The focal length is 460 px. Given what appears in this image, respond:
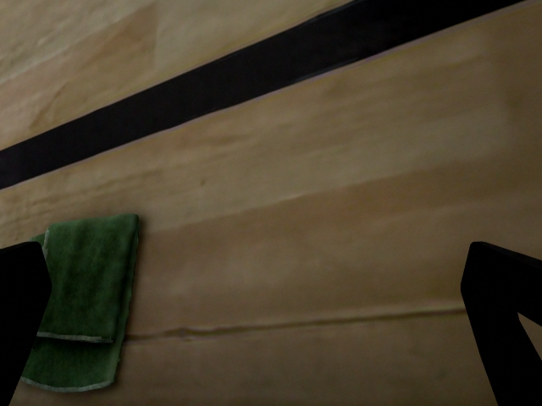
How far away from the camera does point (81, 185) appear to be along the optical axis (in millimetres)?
338

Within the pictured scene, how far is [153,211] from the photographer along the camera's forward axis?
0.960 feet

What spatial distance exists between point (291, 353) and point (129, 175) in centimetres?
16.8

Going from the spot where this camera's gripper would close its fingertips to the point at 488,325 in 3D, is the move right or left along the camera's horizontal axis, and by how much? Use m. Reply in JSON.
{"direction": "right", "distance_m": 0.050}

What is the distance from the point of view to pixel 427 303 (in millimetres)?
195

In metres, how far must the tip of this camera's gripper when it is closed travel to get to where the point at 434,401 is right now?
0.122

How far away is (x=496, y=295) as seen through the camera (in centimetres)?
9.3

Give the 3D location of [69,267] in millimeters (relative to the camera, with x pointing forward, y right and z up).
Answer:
(305, -134, -43)

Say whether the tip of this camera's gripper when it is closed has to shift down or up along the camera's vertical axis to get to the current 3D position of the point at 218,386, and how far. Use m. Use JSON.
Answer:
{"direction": "down", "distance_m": 0.080}

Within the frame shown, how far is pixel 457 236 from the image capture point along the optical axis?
0.642 ft

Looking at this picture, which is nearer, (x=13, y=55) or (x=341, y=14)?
(x=341, y=14)

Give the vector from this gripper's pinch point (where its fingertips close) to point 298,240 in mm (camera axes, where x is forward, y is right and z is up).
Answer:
(126, 18, -5)

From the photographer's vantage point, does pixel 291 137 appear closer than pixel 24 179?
Yes

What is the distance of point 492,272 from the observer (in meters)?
0.095

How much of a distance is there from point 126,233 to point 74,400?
109 mm

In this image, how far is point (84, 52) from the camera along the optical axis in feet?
1.252

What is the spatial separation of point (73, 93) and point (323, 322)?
0.285 m

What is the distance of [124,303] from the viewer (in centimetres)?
28.2

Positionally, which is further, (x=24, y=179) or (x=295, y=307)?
(x=24, y=179)

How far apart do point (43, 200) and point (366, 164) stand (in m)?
0.261

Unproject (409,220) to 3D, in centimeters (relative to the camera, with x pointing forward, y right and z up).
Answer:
(20.8, 6.3, -0.8)

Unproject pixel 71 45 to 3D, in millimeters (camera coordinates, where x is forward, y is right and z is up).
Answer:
(395, -172, 136)

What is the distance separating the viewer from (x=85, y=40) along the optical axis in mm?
386

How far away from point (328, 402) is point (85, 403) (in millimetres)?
162

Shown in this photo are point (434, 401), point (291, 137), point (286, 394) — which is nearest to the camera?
point (434, 401)

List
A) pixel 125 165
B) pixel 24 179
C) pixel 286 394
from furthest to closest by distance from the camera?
pixel 24 179
pixel 125 165
pixel 286 394
